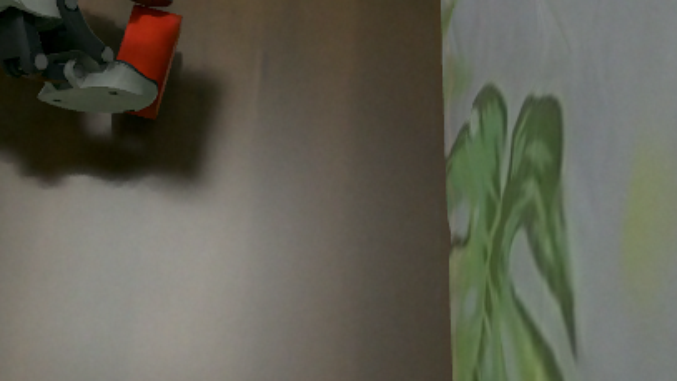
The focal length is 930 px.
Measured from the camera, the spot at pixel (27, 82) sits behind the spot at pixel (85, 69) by 76 mm.
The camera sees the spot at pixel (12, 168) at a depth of 517 mm.
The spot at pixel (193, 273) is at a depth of 516 mm.
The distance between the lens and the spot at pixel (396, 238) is 546 mm.
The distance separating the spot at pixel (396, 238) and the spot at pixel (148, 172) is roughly 149 mm.
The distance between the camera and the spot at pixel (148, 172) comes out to 531 mm.
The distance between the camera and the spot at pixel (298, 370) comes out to 509 mm.
